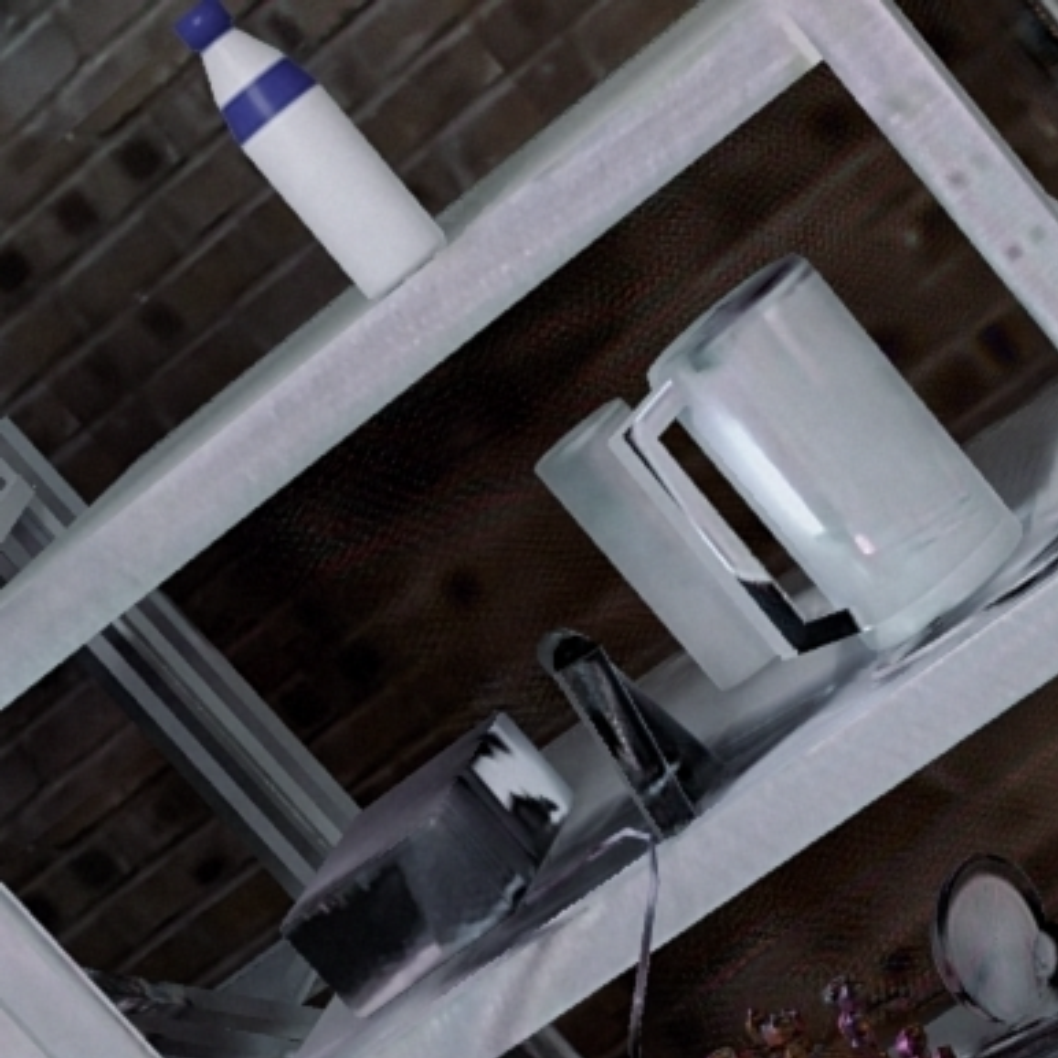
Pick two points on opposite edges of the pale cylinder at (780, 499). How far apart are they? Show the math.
Physical span ~ 19.3 cm
Edges: (704, 561), (914, 392)
Apparent span = sqrt((914 - 704)**2 + (561 - 392)**2) = 270 px
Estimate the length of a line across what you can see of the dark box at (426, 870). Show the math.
Physical span ~ 26.2 cm
Edges: (305, 961), (557, 773)
Apparent span = sqrt((557 - 305)**2 + (961 - 773)**2) = 314 px
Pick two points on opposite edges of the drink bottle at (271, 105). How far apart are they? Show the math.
Physical span ~ 22.4 cm
Edges: (191, 9), (410, 272)
Apparent span = sqrt((410 - 191)**2 + (272 - 9)**2) = 342 px
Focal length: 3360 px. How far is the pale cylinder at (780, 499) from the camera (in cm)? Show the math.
Depth = focal length * physical span / apparent span = 3360 * 19.3 / 270 = 240.2 cm
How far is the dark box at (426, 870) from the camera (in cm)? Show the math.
Depth = focal length * physical span / apparent span = 3360 * 26.2 / 314 = 280.4 cm
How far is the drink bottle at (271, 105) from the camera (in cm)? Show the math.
Depth = focal length * physical span / apparent span = 3360 * 22.4 / 342 = 220.1 cm
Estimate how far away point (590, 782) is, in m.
2.772
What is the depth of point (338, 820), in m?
3.064
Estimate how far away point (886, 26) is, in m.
2.125
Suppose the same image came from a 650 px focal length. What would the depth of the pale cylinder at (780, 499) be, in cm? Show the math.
Depth = focal length * physical span / apparent span = 650 * 19.3 / 270 = 46.5 cm
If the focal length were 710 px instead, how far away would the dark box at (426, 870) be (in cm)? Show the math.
Depth = focal length * physical span / apparent span = 710 * 26.2 / 314 = 59.2 cm
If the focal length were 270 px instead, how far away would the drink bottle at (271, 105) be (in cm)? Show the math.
Depth = focal length * physical span / apparent span = 270 * 22.4 / 342 = 17.7 cm
